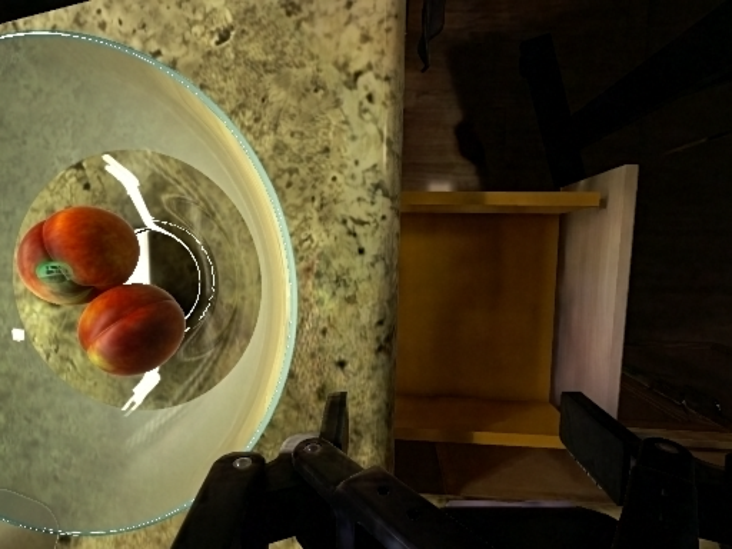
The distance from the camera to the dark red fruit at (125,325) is 247 mm.
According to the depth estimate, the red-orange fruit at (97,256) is 251 mm from the camera.
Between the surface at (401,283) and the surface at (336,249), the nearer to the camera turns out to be the surface at (336,249).
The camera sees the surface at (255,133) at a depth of 298 mm.
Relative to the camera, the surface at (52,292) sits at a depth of 249 mm.
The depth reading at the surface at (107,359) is 249 mm.
